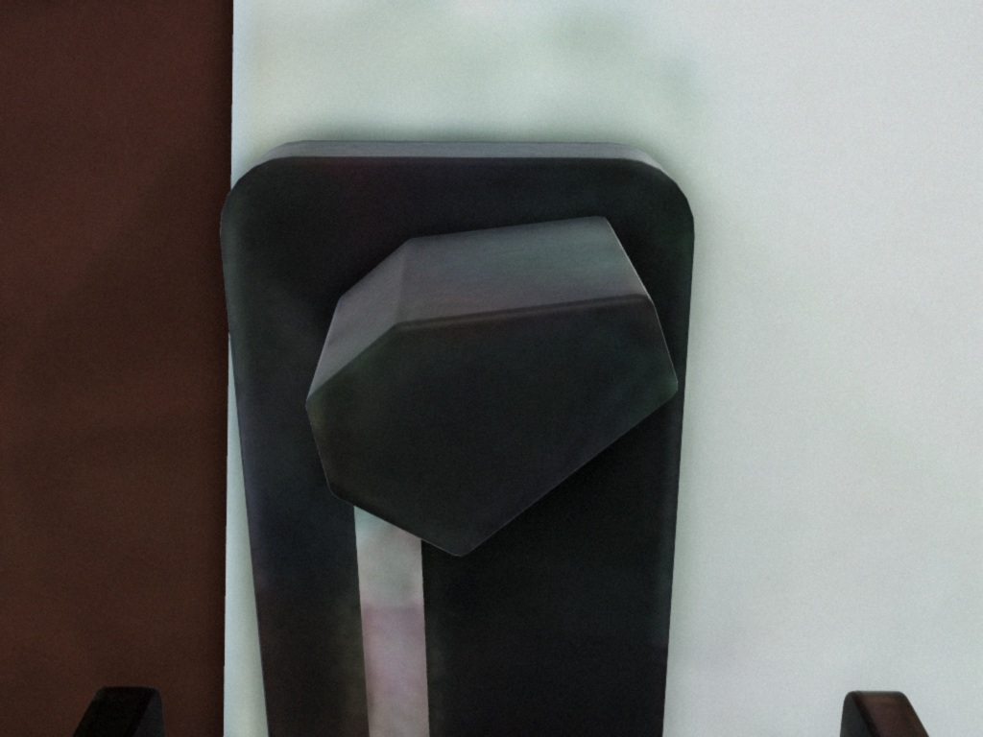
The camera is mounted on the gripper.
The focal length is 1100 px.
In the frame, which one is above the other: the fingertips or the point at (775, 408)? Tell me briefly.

In the frame, the point at (775, 408) is above the fingertips.

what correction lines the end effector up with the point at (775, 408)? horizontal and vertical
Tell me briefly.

Translate 4.2 centimetres right and 3.1 centimetres up.

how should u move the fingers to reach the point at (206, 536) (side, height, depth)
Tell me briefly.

To get to the point at (206, 536): 4.8 centimetres left, 0.5 centimetres up and 3.2 centimetres forward.

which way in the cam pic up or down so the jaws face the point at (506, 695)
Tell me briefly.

Shift down.

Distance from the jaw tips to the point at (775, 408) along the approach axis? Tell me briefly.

2.6 centimetres along the approach axis.

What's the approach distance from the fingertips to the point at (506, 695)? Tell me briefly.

Around 1.2 centimetres forward.

